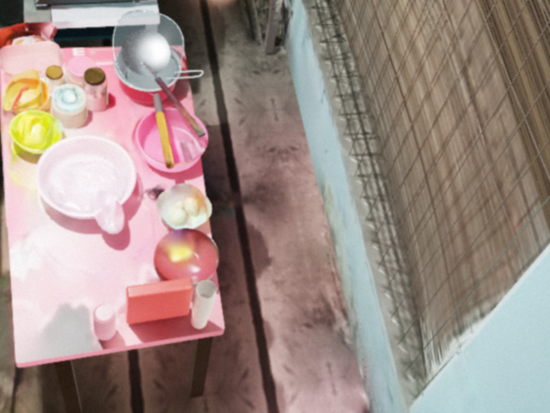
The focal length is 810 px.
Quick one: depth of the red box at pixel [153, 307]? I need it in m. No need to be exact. 2.1
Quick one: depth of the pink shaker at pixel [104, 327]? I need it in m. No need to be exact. 2.1
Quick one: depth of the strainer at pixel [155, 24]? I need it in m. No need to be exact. 2.6
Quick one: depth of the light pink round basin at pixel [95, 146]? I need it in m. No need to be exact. 2.4
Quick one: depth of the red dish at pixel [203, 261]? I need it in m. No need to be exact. 2.3
